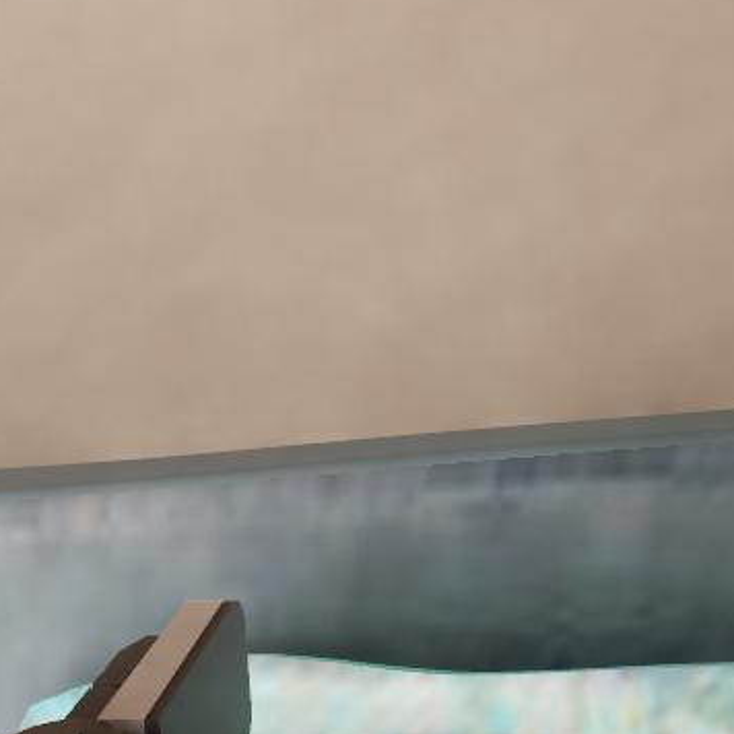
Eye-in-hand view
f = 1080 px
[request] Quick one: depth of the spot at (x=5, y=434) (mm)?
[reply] 1011 mm
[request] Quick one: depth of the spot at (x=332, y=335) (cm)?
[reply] 96.2 cm
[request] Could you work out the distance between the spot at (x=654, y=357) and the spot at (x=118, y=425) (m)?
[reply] 0.481 m
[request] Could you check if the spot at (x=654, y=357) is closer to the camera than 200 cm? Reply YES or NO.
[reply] YES
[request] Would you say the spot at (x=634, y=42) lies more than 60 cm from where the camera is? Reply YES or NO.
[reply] YES
